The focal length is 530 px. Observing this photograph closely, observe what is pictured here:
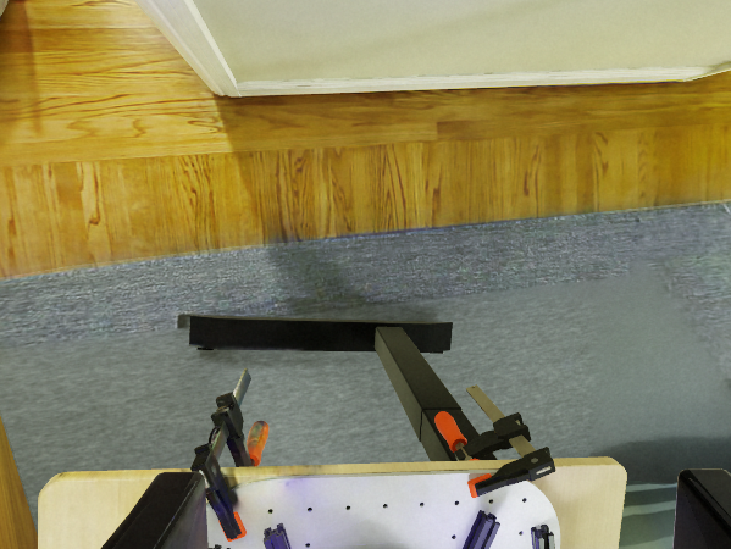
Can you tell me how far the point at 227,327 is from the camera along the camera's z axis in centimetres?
134.2

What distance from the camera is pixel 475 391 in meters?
0.796

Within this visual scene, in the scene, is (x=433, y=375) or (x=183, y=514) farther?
(x=433, y=375)

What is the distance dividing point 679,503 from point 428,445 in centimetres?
79.2

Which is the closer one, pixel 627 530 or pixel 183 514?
pixel 183 514

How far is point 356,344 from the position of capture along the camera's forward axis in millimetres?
1391

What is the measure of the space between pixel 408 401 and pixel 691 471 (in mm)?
927

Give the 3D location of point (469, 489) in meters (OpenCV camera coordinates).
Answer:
(0.115, 0.236, 0.586)

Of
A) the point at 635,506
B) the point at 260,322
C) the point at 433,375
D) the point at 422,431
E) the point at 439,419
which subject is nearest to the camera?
the point at 439,419

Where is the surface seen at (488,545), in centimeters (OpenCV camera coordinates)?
(13.5, 29.4, 58.2)

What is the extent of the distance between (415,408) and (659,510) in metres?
0.973

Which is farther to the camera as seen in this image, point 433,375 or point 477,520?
point 433,375

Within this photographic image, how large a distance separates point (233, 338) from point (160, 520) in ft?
4.311

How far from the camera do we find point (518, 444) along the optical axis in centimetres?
63.3

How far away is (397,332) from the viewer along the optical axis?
52.90 inches

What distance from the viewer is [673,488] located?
148.7 centimetres

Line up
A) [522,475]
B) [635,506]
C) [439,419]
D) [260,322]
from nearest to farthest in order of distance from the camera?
[522,475]
[439,419]
[260,322]
[635,506]

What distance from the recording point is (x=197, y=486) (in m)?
0.083

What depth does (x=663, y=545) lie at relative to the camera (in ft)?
4.537

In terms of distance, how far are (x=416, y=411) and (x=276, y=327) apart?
54.9 cm

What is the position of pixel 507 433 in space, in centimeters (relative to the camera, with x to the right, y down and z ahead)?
(17.5, 19.5, 64.9)

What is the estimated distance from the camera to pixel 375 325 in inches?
54.69

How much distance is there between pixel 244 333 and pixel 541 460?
913 mm
